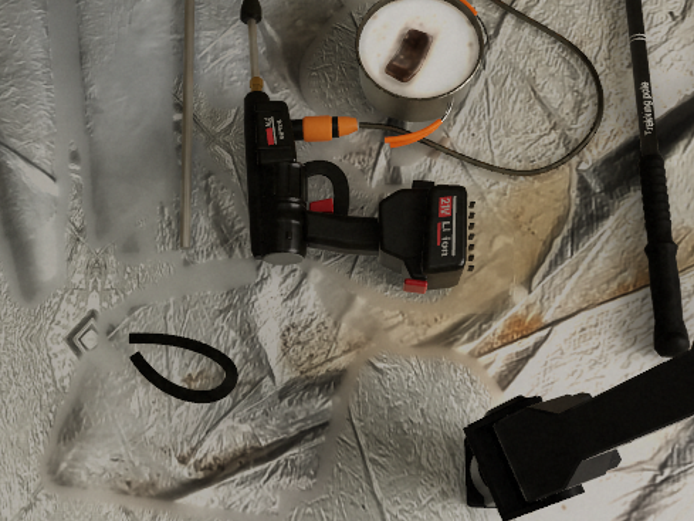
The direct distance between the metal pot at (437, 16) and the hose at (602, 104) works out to 7.5 inches.
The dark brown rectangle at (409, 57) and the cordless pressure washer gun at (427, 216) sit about 6.8 inches from each other.
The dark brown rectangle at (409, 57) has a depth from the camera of 40.8 inches.
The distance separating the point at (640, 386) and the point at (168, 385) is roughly 18.0 inches.
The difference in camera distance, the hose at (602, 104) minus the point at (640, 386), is 13.7 inches.
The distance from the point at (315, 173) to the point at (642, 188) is 12.6 inches.
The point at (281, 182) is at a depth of 39.8 inches.
